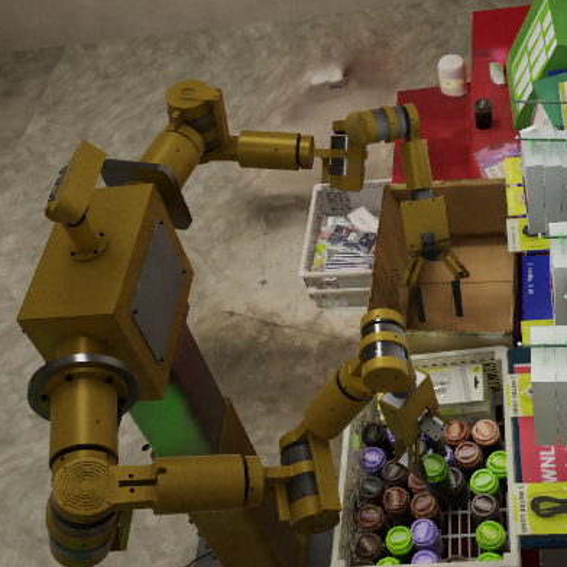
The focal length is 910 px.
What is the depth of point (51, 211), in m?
1.458
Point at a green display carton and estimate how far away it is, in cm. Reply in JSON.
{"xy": [559, 48], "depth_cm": 221.1}
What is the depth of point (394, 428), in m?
1.426
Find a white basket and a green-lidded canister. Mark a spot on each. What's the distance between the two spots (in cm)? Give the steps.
White basket: at (512, 566), depth ≈ 144.6 cm
Green-lidded canister: at (437, 479), depth ≈ 153.7 cm
Gap across the image ≈ 16.0 cm
Depth gap = 153.7 - 144.6 = 9.1 cm
Total distance = √(gap across the image² + depth gap²) = √(16.0² + 9.1²) = 18.4 cm
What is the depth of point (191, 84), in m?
1.893
